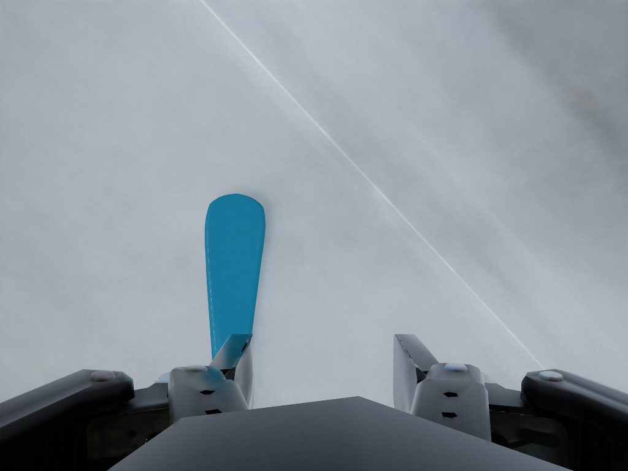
**Distance between the blue plastic knife seen at column 230, row 298 and pixel column 436, row 79 please
(in centimetres)**
I get 11.4 cm.

**Figure out the depth difference between the blue plastic knife seen at column 230, row 298 and the closer pixel column 543, row 83
(in centimetres)**
About 8.7 cm further away.

**Using depth, how far is pixel column 34, row 7 from pixel column 408, row 157 in centimetres?**
My estimate is 15.4 cm.

